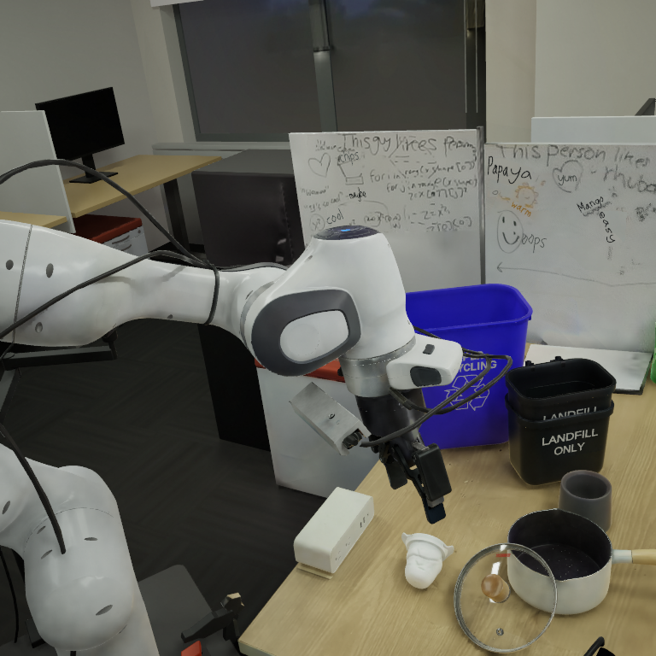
From the viewpoint of this photo, the white power box at 343,509 is 4.4 feet away.
From the viewpoint of this photo, the surface at 443,562 is 4.2 feet away.
From the viewpoint of this photo, the clear glass lid at 503,604 is 3.6 feet away.
From the viewpoint of this photo, the black landfill bin at 562,445 is 4.5 feet away.
From the viewpoint of this photo, the surface at 494,592 is 3.6 feet away.
From the viewpoint of this photo, the surface at 448,653 is 3.6 feet away.
The depth of the surface at 330,562 is 4.1 feet.
Comparing the surface at 162,655 with the surface at 154,553, the object at greater depth is the surface at 154,553.
